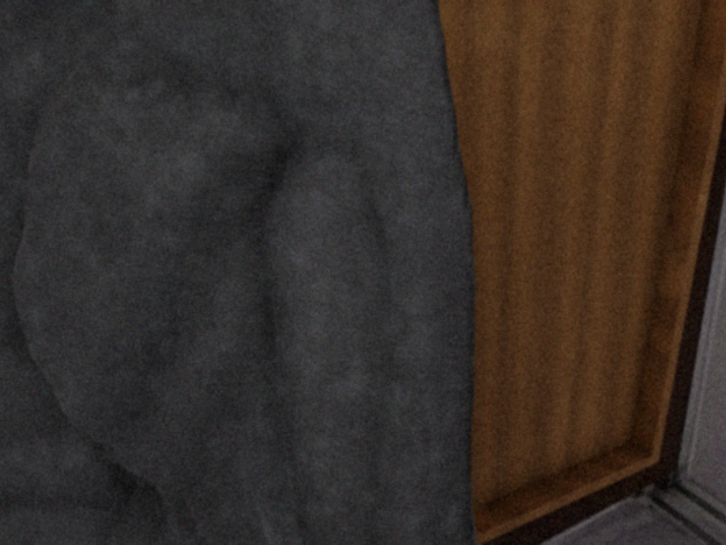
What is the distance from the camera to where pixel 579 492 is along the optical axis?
318 mm

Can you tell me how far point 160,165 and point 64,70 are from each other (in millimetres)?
42

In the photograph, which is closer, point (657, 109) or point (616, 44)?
point (616, 44)

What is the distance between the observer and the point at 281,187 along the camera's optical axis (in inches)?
3.31

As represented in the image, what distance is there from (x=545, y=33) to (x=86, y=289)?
0.211 meters

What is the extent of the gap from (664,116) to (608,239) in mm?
70

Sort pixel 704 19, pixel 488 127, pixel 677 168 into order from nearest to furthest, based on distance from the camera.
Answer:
pixel 488 127, pixel 704 19, pixel 677 168

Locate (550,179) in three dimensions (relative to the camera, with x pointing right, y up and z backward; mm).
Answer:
(92, 45, -259)

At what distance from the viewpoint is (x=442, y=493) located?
0.080m

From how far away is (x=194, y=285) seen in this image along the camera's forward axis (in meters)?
0.109

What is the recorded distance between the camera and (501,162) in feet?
0.799

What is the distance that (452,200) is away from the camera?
79 millimetres

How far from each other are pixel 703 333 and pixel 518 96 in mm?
277

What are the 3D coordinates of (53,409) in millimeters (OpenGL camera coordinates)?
(-90, -40, -161)

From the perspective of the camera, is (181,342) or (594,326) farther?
(594,326)

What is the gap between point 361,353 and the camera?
0.084 m

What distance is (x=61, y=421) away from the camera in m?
0.165
